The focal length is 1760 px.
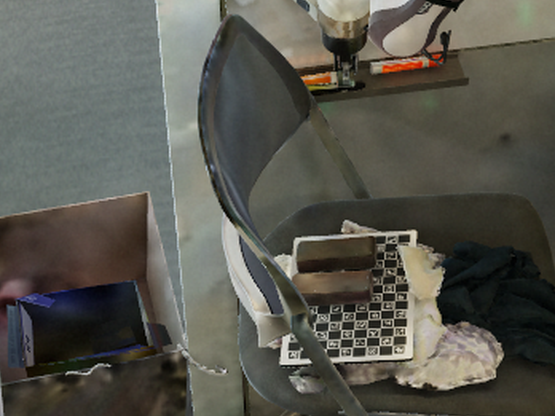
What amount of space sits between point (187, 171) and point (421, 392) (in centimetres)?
68.2

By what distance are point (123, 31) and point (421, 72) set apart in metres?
1.716

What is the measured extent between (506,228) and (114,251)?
3.836 feet

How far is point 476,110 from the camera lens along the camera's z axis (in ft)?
10.174

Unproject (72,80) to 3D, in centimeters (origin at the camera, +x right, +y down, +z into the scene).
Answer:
(-51.3, -31.9, 441.5)

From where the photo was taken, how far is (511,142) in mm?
3166

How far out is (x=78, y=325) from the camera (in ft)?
11.682

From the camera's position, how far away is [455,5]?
2580 millimetres

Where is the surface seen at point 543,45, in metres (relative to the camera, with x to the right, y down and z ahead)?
(0.454, -0.278, 3.023)

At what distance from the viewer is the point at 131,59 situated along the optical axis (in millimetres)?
4470

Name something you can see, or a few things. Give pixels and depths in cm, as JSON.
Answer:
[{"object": "whiteboard eraser", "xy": [350, 254], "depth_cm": 278.9}, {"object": "gray office chair", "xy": [232, 129], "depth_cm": 261.3}, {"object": "dark blue box", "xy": [94, 322], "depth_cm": 356.1}]

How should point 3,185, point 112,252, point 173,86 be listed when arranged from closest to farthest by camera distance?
point 173,86 → point 112,252 → point 3,185

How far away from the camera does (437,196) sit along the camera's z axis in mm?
2955

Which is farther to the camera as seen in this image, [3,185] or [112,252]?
[3,185]

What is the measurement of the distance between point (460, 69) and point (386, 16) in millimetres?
408

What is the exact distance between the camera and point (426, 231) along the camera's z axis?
2902 millimetres

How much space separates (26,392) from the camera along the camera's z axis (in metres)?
3.375
